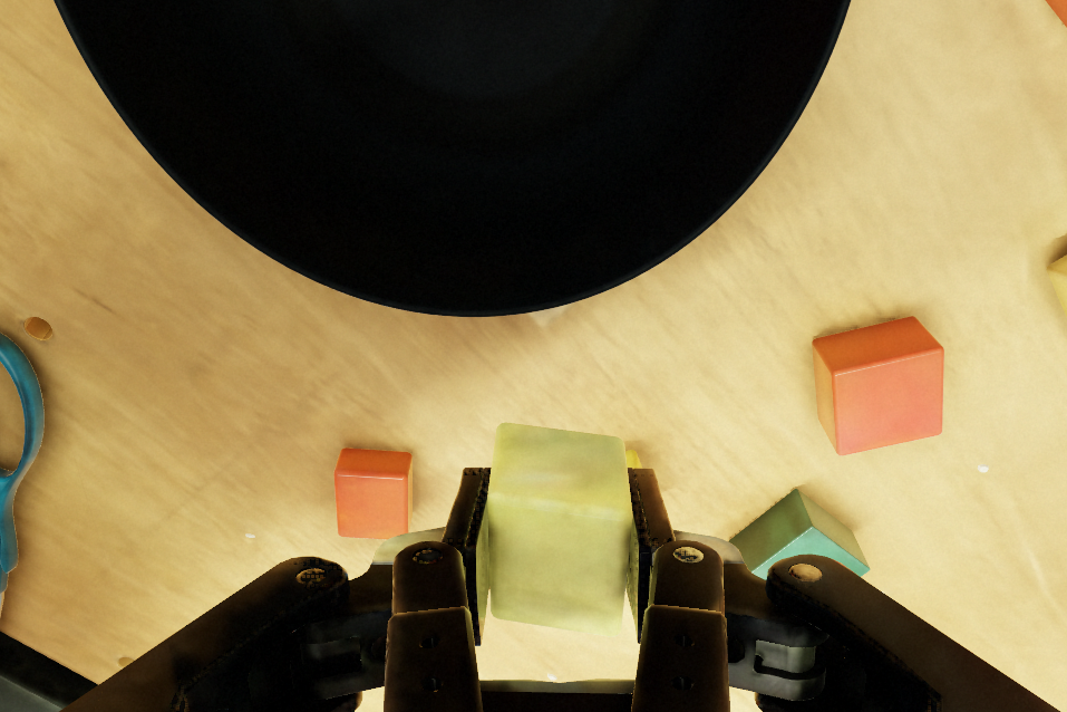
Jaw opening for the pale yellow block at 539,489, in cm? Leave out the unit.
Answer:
3
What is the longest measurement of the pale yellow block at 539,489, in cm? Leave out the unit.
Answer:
4
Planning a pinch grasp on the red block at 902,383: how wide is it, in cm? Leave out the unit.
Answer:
4
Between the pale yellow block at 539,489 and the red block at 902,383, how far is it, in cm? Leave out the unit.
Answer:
17
